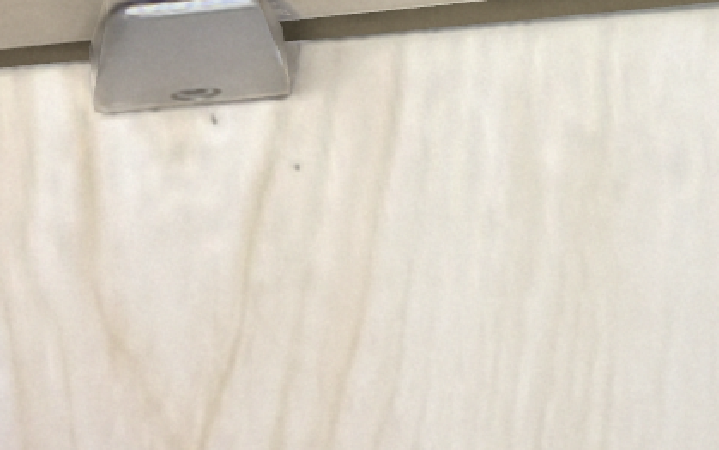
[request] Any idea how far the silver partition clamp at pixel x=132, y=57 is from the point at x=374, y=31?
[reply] 6.6 cm
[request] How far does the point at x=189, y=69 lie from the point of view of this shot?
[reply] 95.9 cm
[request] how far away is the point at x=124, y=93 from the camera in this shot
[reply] 96.7 cm
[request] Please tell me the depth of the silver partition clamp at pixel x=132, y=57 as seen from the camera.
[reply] 95.0 cm
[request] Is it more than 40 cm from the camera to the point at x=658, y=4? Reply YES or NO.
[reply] YES
